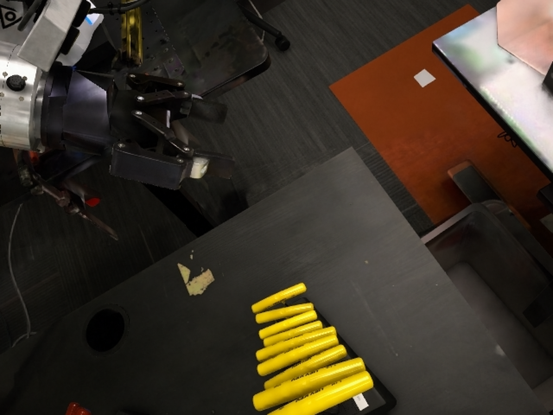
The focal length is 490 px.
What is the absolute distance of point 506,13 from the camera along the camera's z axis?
38.75 inches

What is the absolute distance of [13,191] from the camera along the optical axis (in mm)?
761

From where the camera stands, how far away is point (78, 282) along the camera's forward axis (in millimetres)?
1763

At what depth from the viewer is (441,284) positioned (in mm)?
722

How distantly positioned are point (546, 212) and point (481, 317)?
1.253 feet

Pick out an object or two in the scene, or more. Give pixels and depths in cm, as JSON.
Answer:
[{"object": "largest yellow wrench", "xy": [327, 393], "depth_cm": 49.9}, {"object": "smallest yellow wrench", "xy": [293, 290], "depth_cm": 66.3}]

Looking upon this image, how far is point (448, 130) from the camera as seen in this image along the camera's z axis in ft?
5.409

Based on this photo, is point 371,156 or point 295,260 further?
point 371,156

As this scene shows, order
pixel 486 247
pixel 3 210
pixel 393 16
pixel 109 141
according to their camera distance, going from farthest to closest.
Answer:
pixel 393 16 → pixel 486 247 → pixel 3 210 → pixel 109 141

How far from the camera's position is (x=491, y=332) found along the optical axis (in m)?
1.360

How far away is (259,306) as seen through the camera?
66.5cm

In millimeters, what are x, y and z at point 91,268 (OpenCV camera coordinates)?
(-675, 222, 1774)

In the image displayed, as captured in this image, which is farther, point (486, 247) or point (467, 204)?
point (467, 204)

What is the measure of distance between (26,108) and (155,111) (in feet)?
0.363

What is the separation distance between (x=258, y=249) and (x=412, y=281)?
0.252 metres

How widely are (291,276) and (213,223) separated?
1.658 ft

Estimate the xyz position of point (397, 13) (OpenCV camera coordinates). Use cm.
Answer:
(47.5, -76.0, 190.8)

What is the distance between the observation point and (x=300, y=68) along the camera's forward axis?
1915 mm
